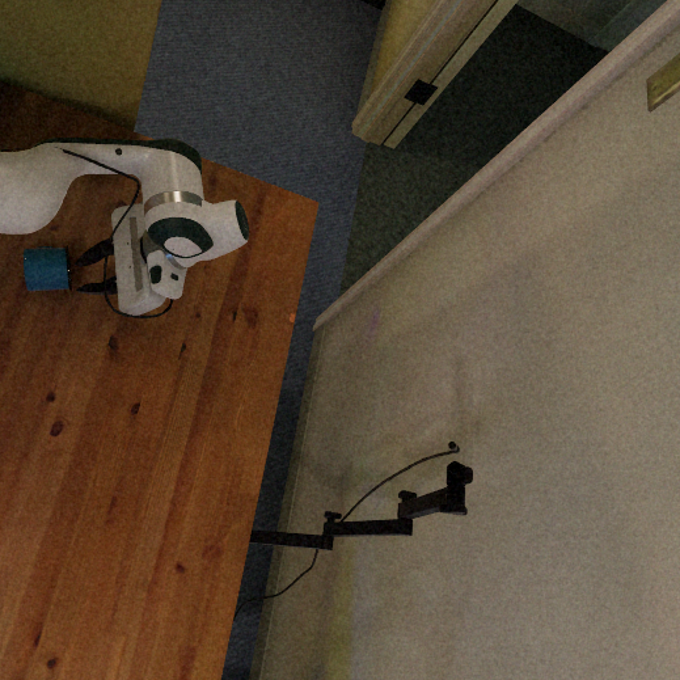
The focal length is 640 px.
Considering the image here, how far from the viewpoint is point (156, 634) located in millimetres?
1136

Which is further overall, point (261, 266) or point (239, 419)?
point (261, 266)

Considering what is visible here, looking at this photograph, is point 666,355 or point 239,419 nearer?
point 666,355

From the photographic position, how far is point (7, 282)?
1211mm

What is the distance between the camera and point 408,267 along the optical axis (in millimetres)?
1671

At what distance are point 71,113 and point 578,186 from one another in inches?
41.64

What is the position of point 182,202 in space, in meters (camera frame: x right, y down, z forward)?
(-0.241, -0.212, 0.967)

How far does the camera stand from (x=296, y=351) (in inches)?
87.85

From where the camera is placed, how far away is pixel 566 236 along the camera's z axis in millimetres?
1071

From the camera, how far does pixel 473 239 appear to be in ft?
4.52

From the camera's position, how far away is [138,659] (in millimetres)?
1114

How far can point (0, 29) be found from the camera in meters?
1.22

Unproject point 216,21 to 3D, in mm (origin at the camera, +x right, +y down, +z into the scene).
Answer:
(-497, -1287, 2530)

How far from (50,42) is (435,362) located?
3.338 ft

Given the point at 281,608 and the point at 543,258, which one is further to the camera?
the point at 281,608

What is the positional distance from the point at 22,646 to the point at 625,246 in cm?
114.4

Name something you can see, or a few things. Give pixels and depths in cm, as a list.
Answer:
- mug [51,260]: 117.4 cm

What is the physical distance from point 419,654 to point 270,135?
6.392 feet
